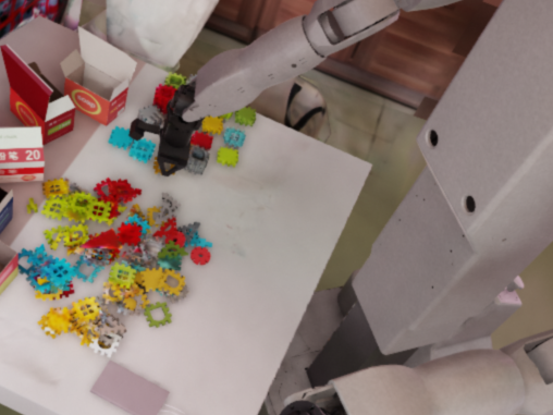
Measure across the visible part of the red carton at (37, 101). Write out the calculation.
True size ≈ 19.7 cm
Edges: (5, 68), (68, 132)
Apparent size = sqrt((68 - 5)^2 + (132 - 68)^2) = 90 px
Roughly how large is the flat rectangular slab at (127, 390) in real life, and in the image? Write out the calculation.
True size ≈ 13.1 cm
Edges: (100, 375), (161, 409)
Apparent size = sqrt((161 - 100)^2 + (409 - 375)^2) = 70 px
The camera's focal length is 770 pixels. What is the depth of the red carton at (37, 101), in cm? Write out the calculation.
Distance from the camera = focal length * true size / apparent size = 770 * 19.7 / 90 = 168.5 cm
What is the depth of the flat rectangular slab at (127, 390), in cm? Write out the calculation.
Distance from the camera = focal length * true size / apparent size = 770 * 13.1 / 70 = 144.1 cm
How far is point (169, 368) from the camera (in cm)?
150.9
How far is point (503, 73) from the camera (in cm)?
98.4
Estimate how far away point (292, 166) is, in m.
1.915
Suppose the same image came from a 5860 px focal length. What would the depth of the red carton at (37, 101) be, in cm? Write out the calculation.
Distance from the camera = focal length * true size / apparent size = 5860 * 19.7 / 90 = 1282.7 cm
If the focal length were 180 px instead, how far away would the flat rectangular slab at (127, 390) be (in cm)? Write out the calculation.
Distance from the camera = focal length * true size / apparent size = 180 * 13.1 / 70 = 33.7 cm
